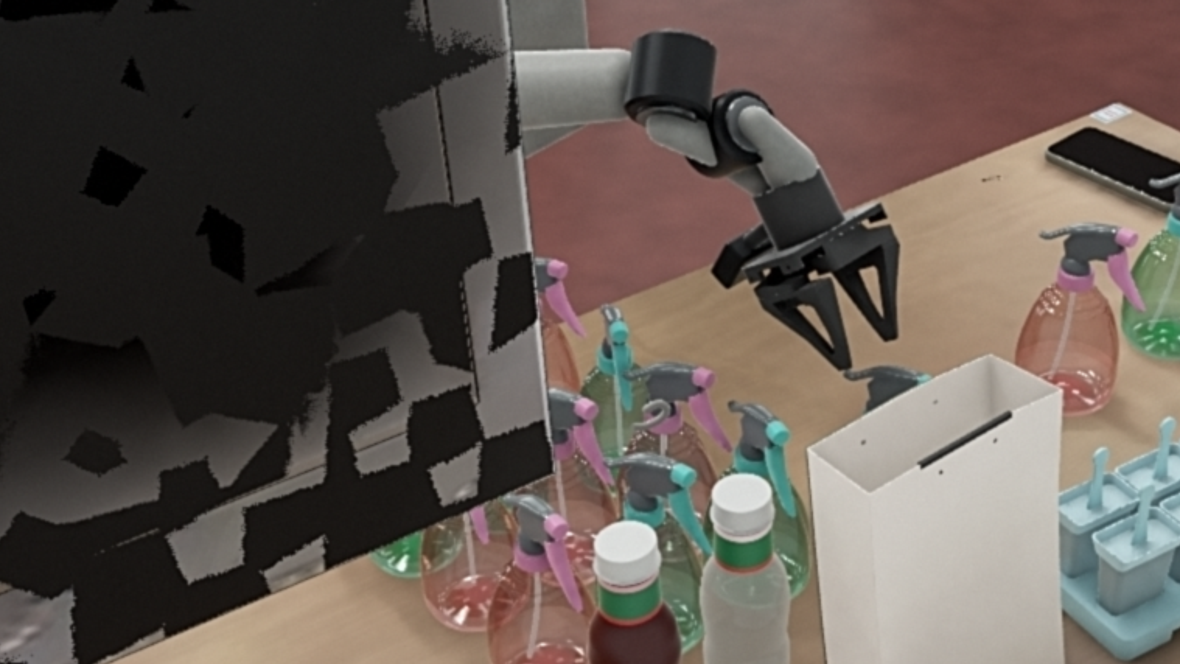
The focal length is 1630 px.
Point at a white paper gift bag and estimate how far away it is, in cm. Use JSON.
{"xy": [928, 470], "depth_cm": 106.5}
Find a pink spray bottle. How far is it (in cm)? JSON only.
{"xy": [1071, 338], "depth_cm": 139.5}
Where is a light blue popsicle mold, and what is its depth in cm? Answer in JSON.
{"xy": [1127, 639], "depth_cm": 120.2}
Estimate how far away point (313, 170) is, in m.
0.66
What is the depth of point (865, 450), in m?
1.13
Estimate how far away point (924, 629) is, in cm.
111.8
